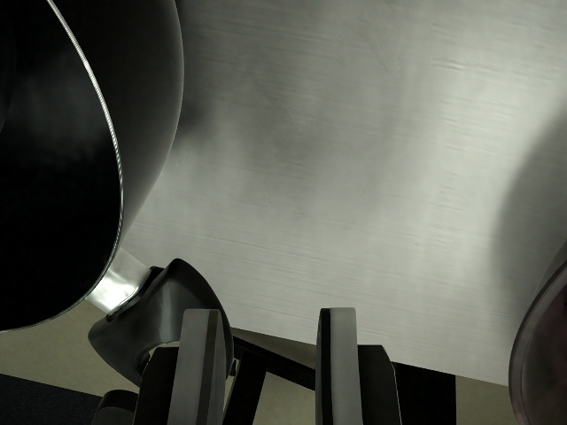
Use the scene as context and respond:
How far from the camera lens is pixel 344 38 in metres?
0.288

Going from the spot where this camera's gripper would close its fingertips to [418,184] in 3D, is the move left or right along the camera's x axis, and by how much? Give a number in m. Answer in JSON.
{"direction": "right", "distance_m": 0.072}

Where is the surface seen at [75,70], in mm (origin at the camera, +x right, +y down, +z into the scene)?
(-105, -72, 323)

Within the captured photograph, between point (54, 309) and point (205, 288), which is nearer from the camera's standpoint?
point (205, 288)

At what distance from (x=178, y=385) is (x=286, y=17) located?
215mm

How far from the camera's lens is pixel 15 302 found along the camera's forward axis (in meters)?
0.315

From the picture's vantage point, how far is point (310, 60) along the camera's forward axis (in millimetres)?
298

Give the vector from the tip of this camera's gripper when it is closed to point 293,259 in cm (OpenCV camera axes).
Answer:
(0.8, 0.5, 25.6)

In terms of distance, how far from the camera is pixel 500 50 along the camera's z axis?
27.7 centimetres

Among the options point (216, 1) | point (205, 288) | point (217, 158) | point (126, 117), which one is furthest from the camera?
point (217, 158)

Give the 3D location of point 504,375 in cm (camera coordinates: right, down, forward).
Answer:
(14.3, 10.6, 41.3)

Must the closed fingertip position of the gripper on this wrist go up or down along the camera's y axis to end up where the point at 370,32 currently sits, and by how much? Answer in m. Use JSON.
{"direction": "up", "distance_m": 0.104}

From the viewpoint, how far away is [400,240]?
14.06 inches

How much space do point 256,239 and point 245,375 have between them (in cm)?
146.8

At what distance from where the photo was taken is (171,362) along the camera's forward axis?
0.116 metres

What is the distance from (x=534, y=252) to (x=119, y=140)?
235 millimetres

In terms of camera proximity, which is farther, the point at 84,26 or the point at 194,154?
the point at 194,154

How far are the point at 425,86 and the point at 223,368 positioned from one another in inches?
8.08

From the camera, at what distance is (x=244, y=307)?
420 mm

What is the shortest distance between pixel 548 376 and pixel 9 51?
33.8 cm

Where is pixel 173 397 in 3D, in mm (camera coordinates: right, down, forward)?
(-18, 31, 105)

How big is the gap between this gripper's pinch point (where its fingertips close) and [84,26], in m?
0.122

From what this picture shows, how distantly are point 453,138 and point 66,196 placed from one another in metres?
0.216

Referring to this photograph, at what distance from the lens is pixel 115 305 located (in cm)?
28.3

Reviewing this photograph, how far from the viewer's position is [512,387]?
32.8cm

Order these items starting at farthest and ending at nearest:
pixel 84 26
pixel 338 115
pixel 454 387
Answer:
pixel 454 387
pixel 338 115
pixel 84 26

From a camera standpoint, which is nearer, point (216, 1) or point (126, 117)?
point (126, 117)
